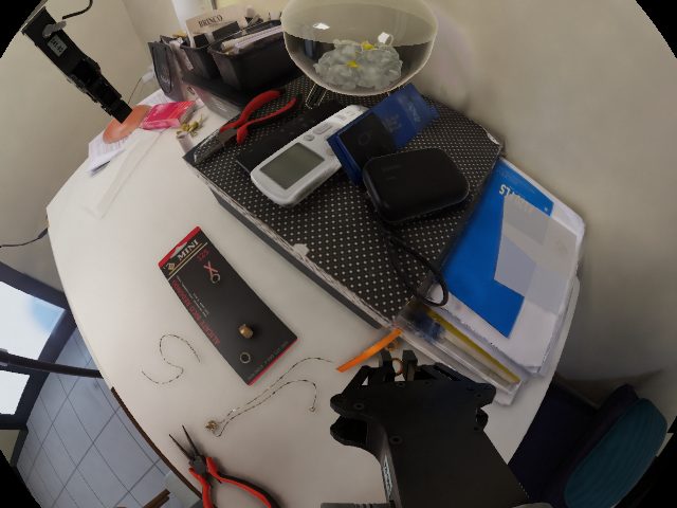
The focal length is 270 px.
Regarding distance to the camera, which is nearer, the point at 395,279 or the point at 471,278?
the point at 395,279

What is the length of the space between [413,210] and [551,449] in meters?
0.76

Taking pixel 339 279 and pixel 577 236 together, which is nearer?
pixel 339 279

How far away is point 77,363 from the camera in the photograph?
101.8cm

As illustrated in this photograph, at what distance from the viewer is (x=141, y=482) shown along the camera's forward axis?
787 mm

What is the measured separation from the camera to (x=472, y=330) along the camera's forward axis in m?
0.21

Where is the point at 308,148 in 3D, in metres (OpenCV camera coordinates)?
(-0.025, -0.089, 0.214)

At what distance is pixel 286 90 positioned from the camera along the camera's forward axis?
280 millimetres

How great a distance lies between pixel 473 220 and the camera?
0.24 meters

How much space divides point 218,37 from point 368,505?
529 mm

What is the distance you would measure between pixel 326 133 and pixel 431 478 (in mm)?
245

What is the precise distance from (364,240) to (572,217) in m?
0.28

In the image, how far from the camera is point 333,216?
8.26 inches

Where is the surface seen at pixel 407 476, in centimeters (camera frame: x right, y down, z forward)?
(2.4, 7.6, 6.7)

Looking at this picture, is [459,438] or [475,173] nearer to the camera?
[459,438]

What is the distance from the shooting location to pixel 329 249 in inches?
7.78

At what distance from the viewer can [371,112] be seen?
22.2cm
